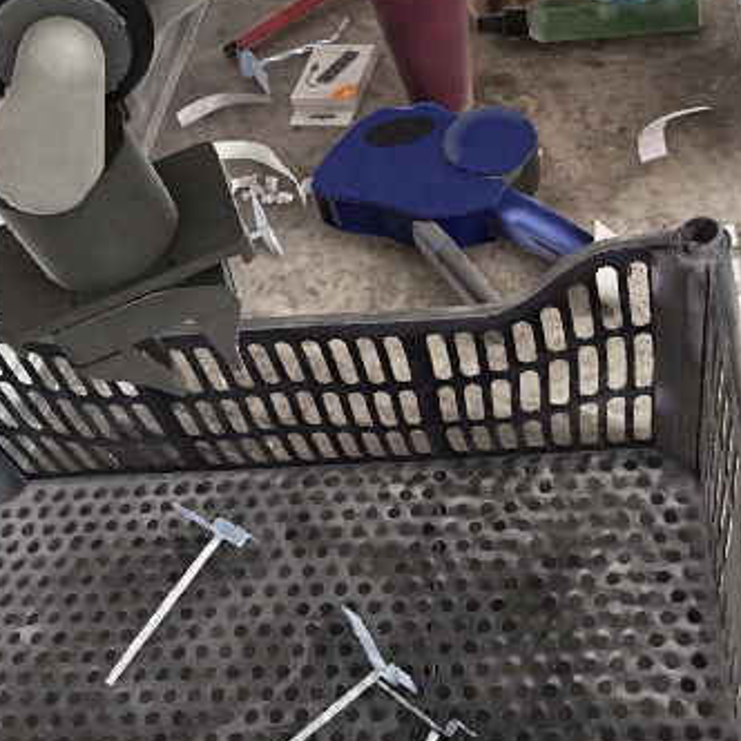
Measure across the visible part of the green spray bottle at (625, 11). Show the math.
Real size ≈ 14.9 cm
Edges: (529, 19), (700, 5)
Size in pixels = √((700 − 529)² + (19 − 5)²) = 172 px
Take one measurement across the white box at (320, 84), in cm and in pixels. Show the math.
Real size ≈ 6.3 cm
Edges: (296, 84), (366, 84)
Size in pixels = 366 − 296 = 70 px
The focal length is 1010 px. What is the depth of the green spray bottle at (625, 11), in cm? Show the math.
Distance from the camera = focal length × real size / size in pixels = 1010 × 14.9 / 172 = 87.5 cm
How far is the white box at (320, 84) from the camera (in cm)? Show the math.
Distance from the camera = focal length × real size / size in pixels = 1010 × 6.3 / 70 = 90.9 cm
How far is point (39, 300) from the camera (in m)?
0.391
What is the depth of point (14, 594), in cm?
63.5
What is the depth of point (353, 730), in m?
0.548
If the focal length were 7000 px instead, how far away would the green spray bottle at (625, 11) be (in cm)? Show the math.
Distance from the camera = focal length × real size / size in pixels = 7000 × 14.9 / 172 = 606.4 cm
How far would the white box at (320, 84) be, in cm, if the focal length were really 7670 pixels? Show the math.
Distance from the camera = focal length × real size / size in pixels = 7670 × 6.3 / 70 = 690.3 cm
